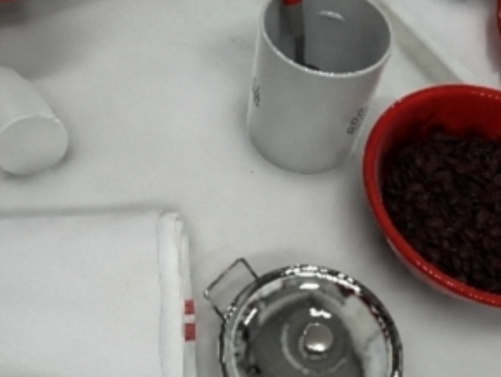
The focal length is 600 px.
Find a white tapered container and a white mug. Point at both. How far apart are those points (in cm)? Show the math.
White tapered container: pixel (14, 99), depth ~ 36.7 cm
White mug: pixel (344, 30), depth ~ 39.9 cm
Offset across the image ~ 21.2 cm
Depth offset = 39.9 - 36.7 = 3.2 cm
Total distance = sqrt(offset across the image**2 + depth offset**2) = sqrt(21.2**2 + 3.2**2) = 21.4 cm
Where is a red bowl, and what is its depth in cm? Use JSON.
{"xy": [439, 104], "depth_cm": 40.3}
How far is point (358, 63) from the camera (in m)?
0.408
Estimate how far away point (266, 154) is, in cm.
41.1
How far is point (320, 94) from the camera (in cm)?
34.7
